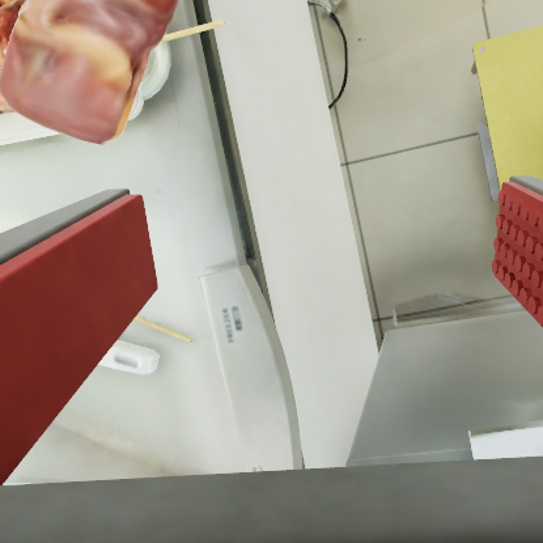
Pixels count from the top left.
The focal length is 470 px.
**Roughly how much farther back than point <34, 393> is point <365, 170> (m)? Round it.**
approx. 1.3 m

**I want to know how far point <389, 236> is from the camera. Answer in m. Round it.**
approx. 1.3 m

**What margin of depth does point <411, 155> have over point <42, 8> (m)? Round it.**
approx. 1.1 m

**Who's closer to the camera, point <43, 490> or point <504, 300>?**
point <43, 490>

